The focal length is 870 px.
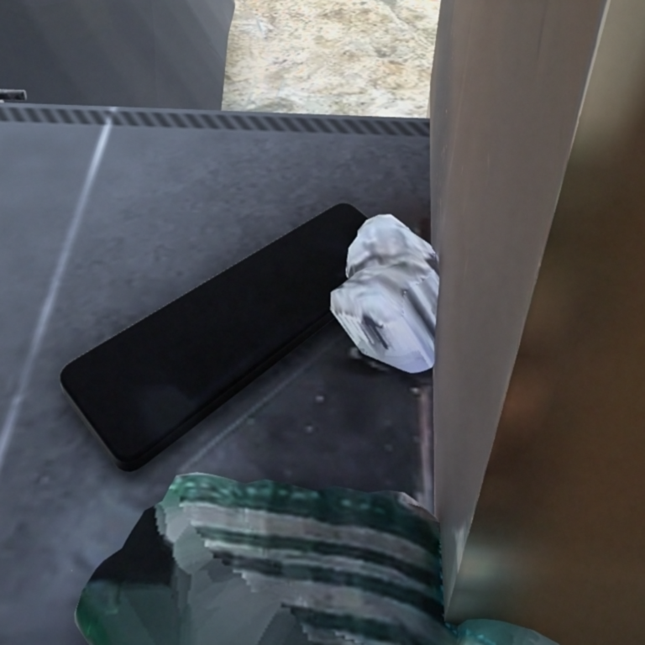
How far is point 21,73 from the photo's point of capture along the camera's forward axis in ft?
1.779

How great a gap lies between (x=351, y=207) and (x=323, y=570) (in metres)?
0.173

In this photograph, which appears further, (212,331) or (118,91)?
(118,91)

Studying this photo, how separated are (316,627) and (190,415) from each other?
0.093 metres

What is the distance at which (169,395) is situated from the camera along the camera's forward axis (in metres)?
0.298

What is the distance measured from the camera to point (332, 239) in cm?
35.6

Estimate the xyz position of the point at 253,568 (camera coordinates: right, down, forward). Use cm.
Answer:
(-1.9, 6.8, 24.1)

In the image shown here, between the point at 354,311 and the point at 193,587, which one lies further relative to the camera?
the point at 354,311

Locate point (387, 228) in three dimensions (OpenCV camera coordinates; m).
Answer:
(0.025, -0.036, 0.331)

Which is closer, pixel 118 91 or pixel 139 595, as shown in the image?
pixel 139 595

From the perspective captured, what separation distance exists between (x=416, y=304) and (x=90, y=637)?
161 millimetres

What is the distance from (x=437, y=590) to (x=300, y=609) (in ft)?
0.129

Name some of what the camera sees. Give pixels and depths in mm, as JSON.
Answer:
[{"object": "black phone", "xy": [195, 375], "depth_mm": 305}, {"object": "crumpled white tissue", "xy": [401, 304], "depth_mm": 315}]

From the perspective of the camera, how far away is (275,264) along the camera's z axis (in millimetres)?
345

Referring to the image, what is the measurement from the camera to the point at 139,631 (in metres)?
0.221

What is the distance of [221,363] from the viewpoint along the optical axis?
30.9cm

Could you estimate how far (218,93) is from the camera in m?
0.685

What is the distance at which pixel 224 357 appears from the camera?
0.311 meters
